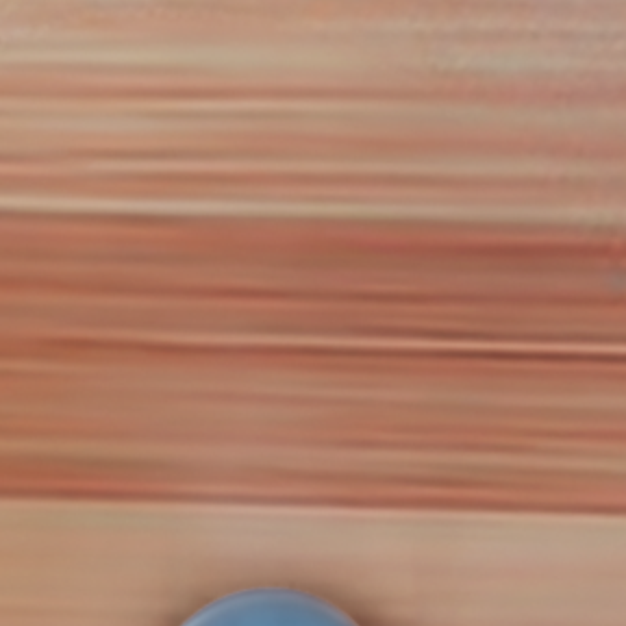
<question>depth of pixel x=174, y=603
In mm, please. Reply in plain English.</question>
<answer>The depth at pixel x=174, y=603 is 69 mm.</answer>
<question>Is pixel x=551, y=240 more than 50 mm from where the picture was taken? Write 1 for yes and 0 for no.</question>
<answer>1</answer>
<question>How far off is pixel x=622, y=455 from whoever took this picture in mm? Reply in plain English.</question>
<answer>The distance between the camera and pixel x=622, y=455 comes out to 71 mm.</answer>
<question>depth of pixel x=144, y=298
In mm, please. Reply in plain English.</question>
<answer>The depth at pixel x=144, y=298 is 69 mm.</answer>
